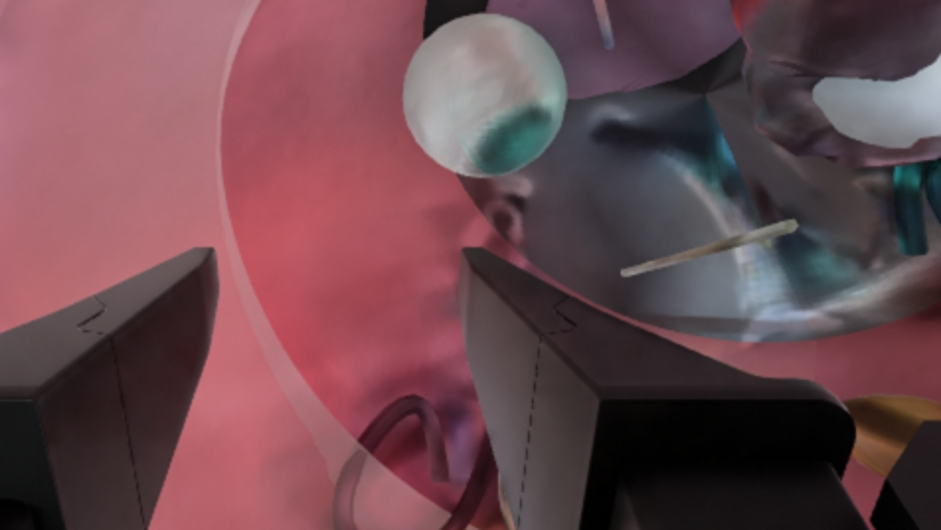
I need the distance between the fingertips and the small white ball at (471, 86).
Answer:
approx 6.5 cm
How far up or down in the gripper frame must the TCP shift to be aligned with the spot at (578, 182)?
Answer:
The TCP, moving up or down in the tool frame to center on the spot at (578, 182), needs to go 3.1 cm down.
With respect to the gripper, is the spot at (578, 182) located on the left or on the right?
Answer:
It's right for the spot at (578, 182).
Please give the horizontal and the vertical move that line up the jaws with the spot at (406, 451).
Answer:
Move the gripper 1.6 cm right and 7.7 cm down.
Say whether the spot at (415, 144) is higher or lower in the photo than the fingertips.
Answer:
The spot at (415, 144) is higher in the photo.
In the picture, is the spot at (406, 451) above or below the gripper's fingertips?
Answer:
The spot at (406, 451) appears below the gripper's fingertips in the picture.
